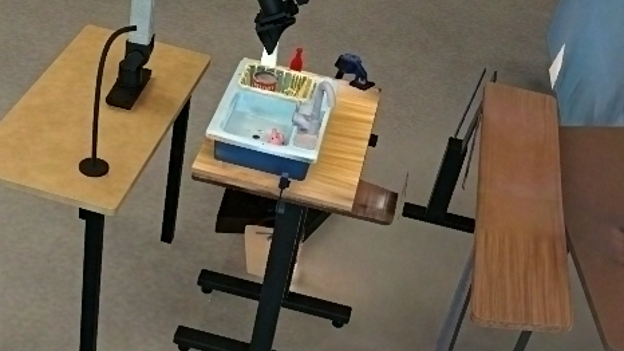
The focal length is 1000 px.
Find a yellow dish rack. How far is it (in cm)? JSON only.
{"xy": [308, 86], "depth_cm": 262.5}
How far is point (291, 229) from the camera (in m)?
2.54
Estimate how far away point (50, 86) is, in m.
2.63
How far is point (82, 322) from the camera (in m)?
2.56
